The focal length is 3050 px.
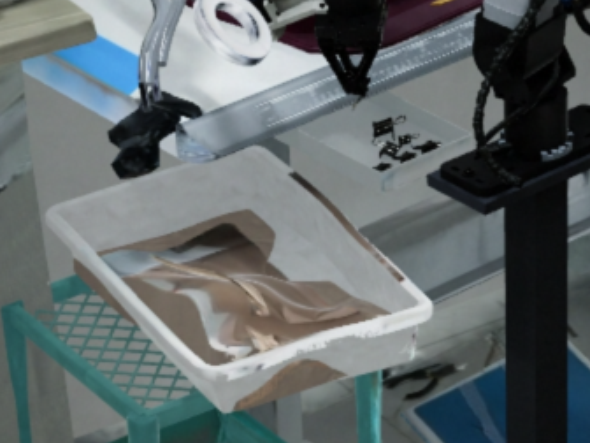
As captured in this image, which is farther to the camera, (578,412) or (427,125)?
(578,412)

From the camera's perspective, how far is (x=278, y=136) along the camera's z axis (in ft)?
10.447

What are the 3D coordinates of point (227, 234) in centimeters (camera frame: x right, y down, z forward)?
(-7.2, 1.4, 327.5)

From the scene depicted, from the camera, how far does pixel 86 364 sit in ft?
10.139

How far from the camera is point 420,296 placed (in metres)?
3.038

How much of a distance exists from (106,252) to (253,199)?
18.3 centimetres

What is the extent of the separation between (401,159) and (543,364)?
25.6 cm

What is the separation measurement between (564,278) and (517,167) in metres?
0.160

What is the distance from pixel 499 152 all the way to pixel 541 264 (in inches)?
5.31

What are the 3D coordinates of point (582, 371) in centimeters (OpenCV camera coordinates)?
(36.9, 19.3, 392.8)

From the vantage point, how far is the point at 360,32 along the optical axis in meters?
3.030

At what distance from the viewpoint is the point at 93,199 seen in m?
3.234

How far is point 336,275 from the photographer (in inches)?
125.69

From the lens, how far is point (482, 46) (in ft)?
9.621

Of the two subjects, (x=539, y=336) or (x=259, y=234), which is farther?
(x=259, y=234)

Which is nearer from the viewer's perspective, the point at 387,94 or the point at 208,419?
the point at 387,94

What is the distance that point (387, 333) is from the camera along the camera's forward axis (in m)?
2.995
